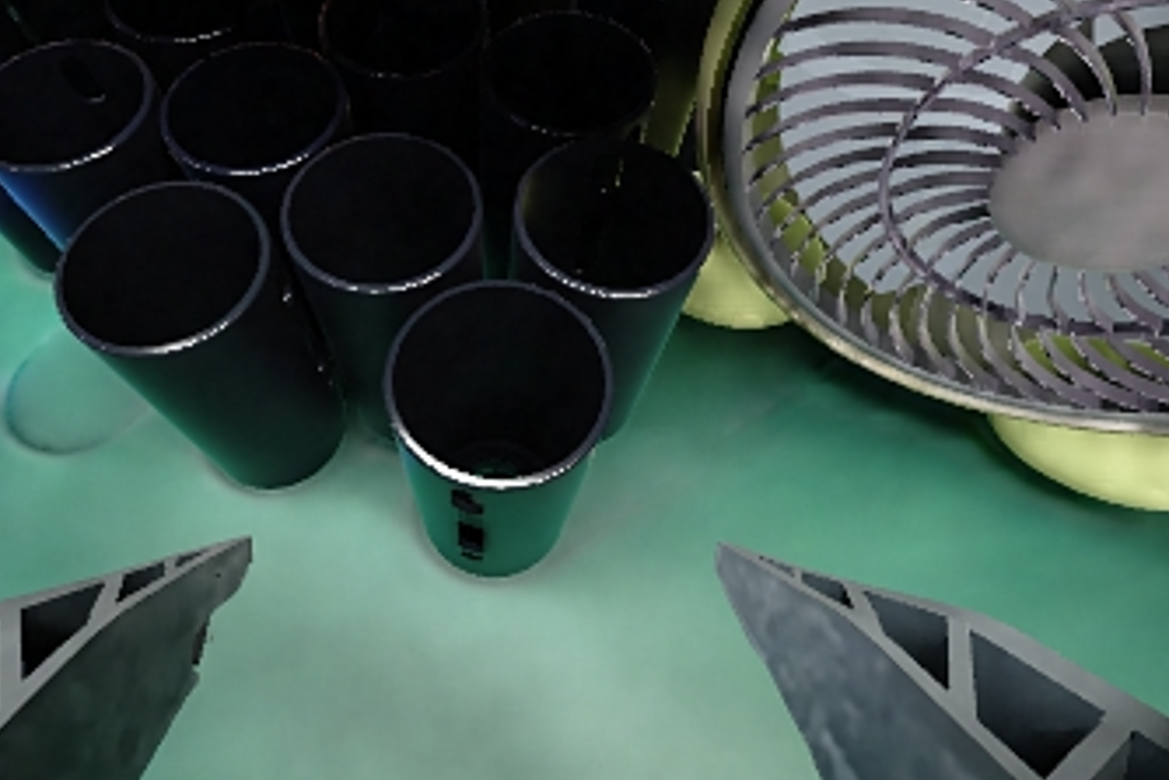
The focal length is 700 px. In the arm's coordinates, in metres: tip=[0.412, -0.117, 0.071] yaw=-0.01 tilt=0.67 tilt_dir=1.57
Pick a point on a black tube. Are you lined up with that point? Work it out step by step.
Black tube: at (523, 407)
Where the gripper would land if lowered straight down: (484, 632)
Error right in the picture: about 0.012 m
Error up in the picture: about 0.065 m
Picture right, in the arm's axes = (cos(yaw), sin(yaw)) = (cos(-0.01), sin(-0.01)) = (1.000, -0.010)
Picture up, in the arm's axes = (-sin(yaw), cos(yaw)) = (0.010, 1.000)
Move = error right * picture right + error up * picture up = 0.012 * (1.000, -0.010) + 0.065 * (0.010, 1.000) = (0.013, 0.065) m
Goal = tip + move = (0.412, -0.117) + (0.013, 0.065) = (0.425, -0.052) m
Length of the move = sqrt(0.013^2 + 0.065^2) = 0.066 m
Lined up (within 0.02 m)? 0.066 >= 0.02, so no
